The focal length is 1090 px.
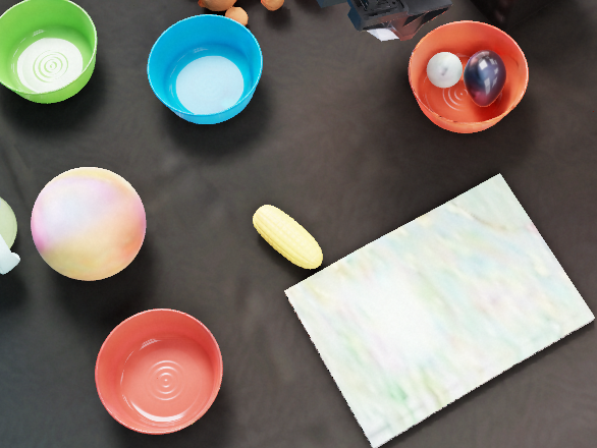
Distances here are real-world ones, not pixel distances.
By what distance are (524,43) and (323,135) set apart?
0.23 m

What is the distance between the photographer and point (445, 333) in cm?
102.6

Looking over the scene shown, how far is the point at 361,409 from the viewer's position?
1002mm

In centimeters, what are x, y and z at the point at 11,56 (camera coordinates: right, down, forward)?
(-30.7, -17.9, 115.8)

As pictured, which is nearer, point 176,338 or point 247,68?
point 176,338

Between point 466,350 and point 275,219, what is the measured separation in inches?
8.58

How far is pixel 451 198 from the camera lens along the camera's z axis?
108.7 centimetres

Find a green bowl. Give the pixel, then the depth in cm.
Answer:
(23, 56), 116.4 cm

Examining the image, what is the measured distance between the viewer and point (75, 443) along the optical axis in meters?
1.01

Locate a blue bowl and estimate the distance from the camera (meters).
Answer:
[224, 68], 1.148 meters

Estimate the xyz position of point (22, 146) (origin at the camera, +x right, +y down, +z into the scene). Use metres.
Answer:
(-0.287, -0.081, 1.128)

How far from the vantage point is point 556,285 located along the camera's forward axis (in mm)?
1039

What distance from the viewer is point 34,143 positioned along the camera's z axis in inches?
44.42

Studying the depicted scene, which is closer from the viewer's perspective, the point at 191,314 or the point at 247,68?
the point at 191,314

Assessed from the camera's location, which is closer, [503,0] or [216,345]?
[216,345]

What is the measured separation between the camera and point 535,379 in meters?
1.02

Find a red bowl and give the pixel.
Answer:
(143, 368)

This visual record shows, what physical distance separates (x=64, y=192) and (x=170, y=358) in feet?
0.61

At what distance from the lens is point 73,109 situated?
1.14 m

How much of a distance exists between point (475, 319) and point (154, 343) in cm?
30.5
